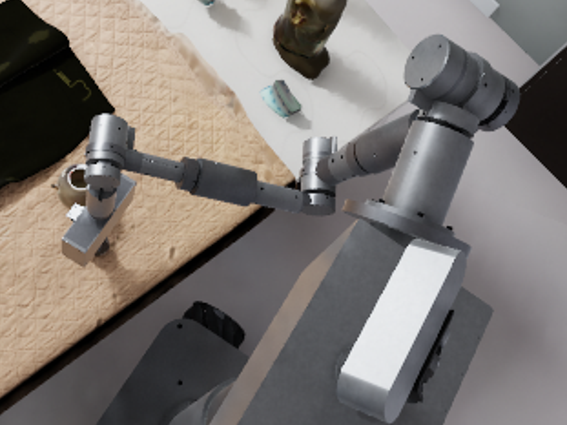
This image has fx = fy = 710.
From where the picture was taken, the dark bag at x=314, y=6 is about 1.42 m away.
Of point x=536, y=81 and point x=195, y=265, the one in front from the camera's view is point x=195, y=265.
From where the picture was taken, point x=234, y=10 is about 1.60 m away.
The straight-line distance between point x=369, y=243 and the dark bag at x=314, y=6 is 0.79 m.
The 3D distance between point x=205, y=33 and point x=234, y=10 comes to 0.10 m.
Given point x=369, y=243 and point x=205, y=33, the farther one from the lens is point x=205, y=33.
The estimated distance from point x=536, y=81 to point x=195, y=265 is 1.56 m.
